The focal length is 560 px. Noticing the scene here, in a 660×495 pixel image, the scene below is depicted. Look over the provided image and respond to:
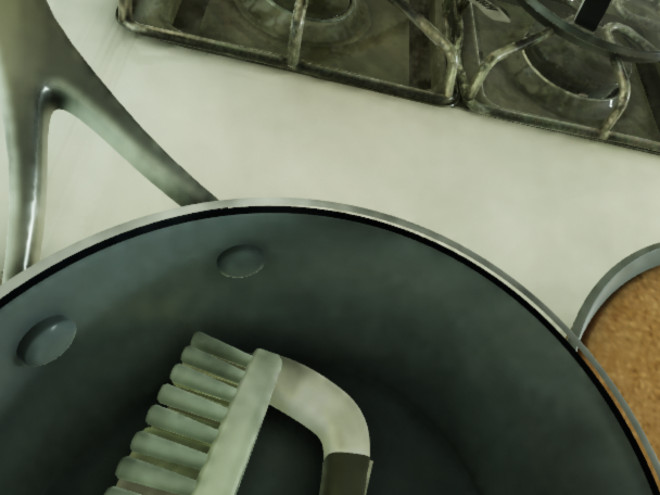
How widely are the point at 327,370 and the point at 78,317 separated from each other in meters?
0.091

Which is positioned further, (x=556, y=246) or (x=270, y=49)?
(x=270, y=49)

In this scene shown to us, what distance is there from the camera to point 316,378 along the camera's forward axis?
179mm

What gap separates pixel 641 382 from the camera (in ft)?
0.639

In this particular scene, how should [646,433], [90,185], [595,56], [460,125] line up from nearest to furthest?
[646,433] → [90,185] → [460,125] → [595,56]

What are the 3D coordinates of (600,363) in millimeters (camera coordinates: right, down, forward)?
(102, 43, 196)

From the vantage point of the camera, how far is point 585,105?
16.92 inches

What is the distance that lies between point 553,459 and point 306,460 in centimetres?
8.0

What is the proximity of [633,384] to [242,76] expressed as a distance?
274 mm

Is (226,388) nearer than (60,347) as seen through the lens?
No

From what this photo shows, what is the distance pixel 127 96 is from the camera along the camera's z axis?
0.324 metres

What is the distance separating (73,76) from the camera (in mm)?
141

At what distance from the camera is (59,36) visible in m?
0.143

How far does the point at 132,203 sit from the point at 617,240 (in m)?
0.278

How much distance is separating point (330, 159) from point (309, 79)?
68 mm

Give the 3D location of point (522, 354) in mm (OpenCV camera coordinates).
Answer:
(55, 30, 151)

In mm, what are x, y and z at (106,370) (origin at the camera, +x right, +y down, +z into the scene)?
(-66, 37, 174)

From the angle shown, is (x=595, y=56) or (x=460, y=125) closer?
(x=460, y=125)

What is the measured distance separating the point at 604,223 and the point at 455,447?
0.690 ft

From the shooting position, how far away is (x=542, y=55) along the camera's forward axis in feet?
1.409

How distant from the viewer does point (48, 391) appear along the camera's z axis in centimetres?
15.5

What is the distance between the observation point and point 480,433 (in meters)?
0.185

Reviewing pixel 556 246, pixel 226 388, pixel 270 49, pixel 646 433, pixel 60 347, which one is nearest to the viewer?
pixel 60 347
